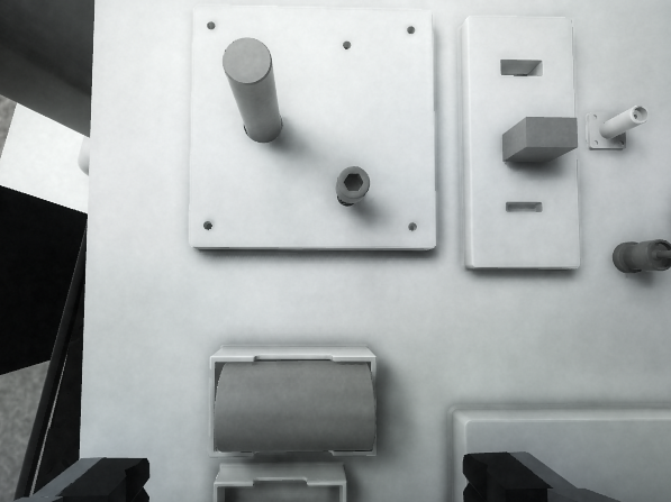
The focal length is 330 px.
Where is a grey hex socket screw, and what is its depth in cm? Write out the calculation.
Location: (350, 183)
Edges: (336, 192), (368, 176)
Size in the image = √((368 − 336)² + (192 − 176)²) = 36 px
Real size ≈ 1.4 cm
Distance = focal length × real size ÷ size in the image = 330 × 1.4 ÷ 36 = 12.8 cm
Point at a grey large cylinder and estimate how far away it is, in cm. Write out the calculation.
Location: (243, 421)
Edges: (214, 407), (375, 404)
Size in the image = √((375 − 214)² + (407 − 404)²) = 161 px
Real size ≈ 5.7 cm
Distance = focal length × real size ÷ size in the image = 330 × 5.7 ÷ 161 = 11.7 cm
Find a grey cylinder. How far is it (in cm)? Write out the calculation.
Location: (242, 69)
Edges: (233, 97), (275, 83)
Size in the image = √((275 − 233)² + (97 − 83)²) = 44 px
Real size ≈ 1.5 cm
Distance = focal length × real size ÷ size in the image = 330 × 1.5 ÷ 44 = 11.2 cm
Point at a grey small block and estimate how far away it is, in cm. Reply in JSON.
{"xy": [520, 138], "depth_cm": 13.5}
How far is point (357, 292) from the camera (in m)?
0.152
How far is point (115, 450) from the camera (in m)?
0.146
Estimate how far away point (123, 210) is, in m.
0.151
